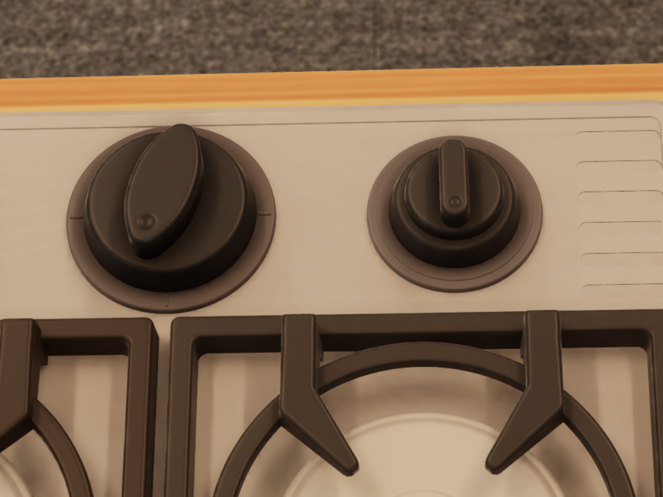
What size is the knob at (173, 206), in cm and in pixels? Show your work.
Physical size ≈ 4.7 cm
Opposite edges: (108, 272), (228, 152)
Apparent size = √((228 − 108)² + (272 − 152)²) = 170 px
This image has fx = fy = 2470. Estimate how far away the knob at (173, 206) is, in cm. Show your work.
Distance from the camera = focal length × physical size / apparent size = 2470 × 4.7 / 170 = 68.3 cm
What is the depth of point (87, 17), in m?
1.353
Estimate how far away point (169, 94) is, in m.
0.718
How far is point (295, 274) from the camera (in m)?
0.676
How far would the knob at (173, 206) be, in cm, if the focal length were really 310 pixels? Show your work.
Distance from the camera = focal length × physical size / apparent size = 310 × 4.7 / 170 = 8.6 cm
